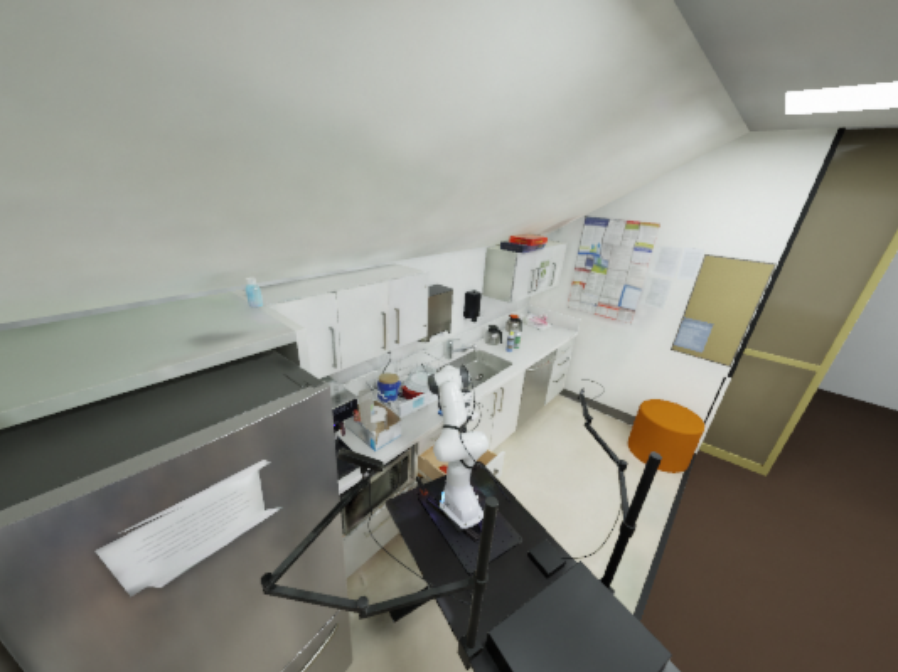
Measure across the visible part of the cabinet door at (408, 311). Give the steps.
Real size ≈ 44.8 cm
Edges: (408, 276), (408, 343)
Size in the image = 343 - 276 = 67 px
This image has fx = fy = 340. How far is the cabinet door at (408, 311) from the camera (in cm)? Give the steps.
Distance from the camera = focal length × real size / size in the image = 340 × 44.8 / 67 = 227.3 cm
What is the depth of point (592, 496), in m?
2.847
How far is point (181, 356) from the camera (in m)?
1.081
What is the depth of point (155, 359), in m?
1.056
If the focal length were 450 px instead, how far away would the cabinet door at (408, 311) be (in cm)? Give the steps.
Distance from the camera = focal length × real size / size in the image = 450 × 44.8 / 67 = 300.9 cm
